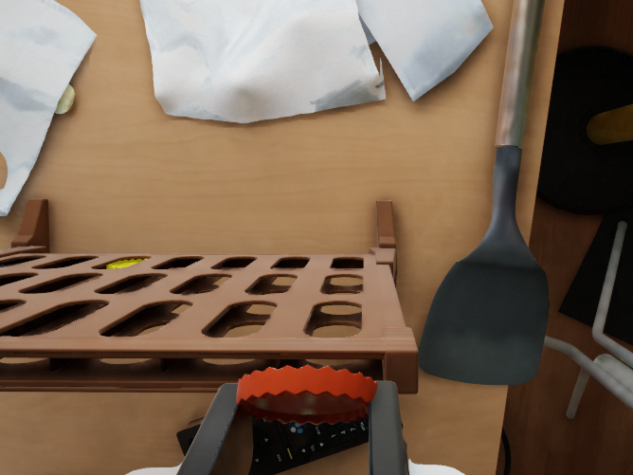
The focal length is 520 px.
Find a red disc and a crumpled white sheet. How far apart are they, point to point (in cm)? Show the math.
Red disc: at (323, 396), depth ≈ 11.7 cm
Crumpled white sheet: at (289, 58), depth ≈ 37.2 cm
Offset across the image ≈ 16.1 cm
Depth offset = 37.2 - 11.7 = 25.5 cm
Distance = √(offset across the image² + depth offset²) = √(16.1² + 25.5²) = 30.2 cm
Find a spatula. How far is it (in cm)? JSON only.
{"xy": [509, 319], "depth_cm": 38.1}
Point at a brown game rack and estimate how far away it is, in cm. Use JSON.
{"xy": [59, 322], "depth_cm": 21.6}
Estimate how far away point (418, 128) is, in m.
0.392
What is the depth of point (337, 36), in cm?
36.8
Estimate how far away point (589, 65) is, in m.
1.072
